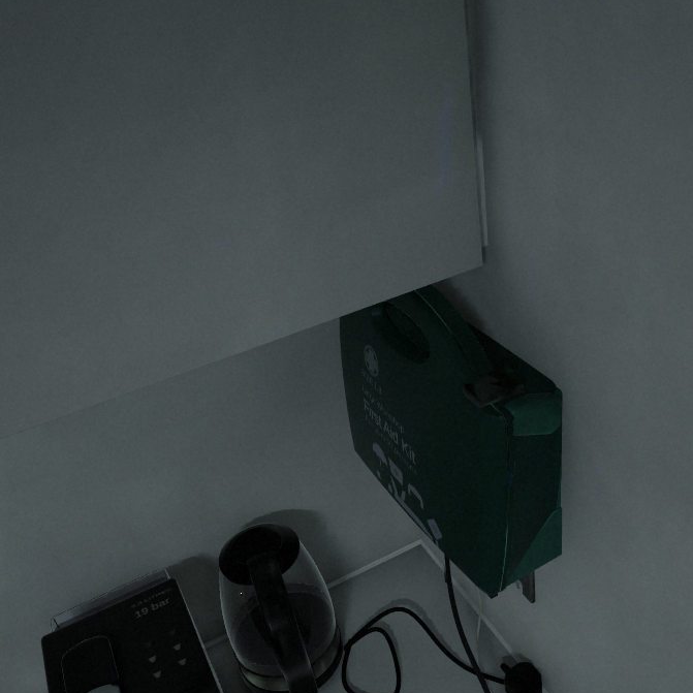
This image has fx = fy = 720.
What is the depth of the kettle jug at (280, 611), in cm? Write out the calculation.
True size: about 15.1 cm
Endpoints: (226, 630), (329, 595)
Apparent size = sqrt((329 - 226)^2 + (630 - 595)^2) = 109 px
Depth = focal length * true size / apparent size = 720 * 15.1 / 109 = 99.7 cm
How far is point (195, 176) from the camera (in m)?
0.551
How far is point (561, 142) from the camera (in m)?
0.578
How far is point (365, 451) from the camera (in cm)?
97.9
